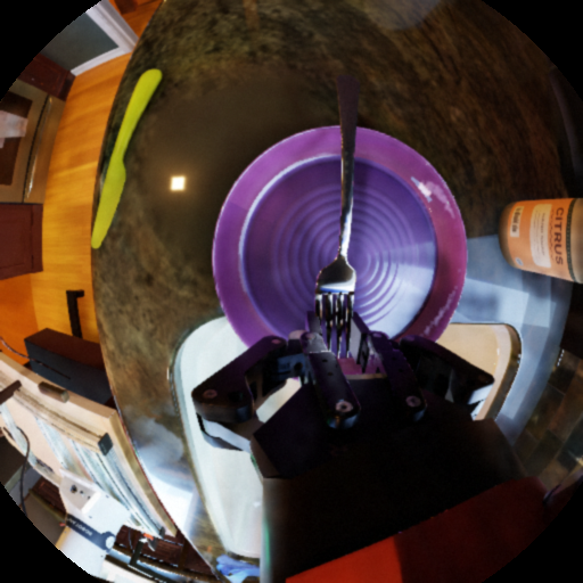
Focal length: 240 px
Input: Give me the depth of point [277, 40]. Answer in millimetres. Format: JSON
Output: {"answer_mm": 126}
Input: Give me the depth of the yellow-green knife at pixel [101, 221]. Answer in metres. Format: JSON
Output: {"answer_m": 0.154}
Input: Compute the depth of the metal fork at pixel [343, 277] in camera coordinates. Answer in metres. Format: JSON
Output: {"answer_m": 0.151}
